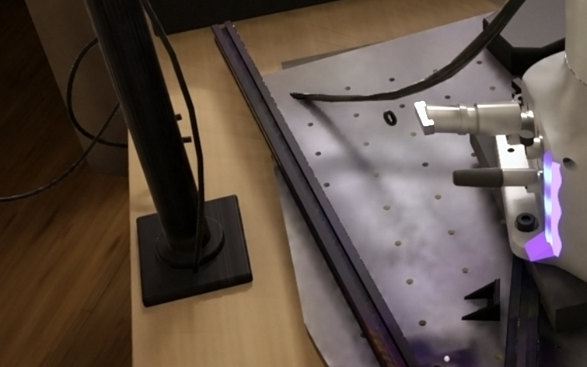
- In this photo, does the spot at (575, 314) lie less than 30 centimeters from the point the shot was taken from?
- No
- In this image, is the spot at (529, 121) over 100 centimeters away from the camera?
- No
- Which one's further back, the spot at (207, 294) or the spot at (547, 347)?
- The spot at (207, 294)
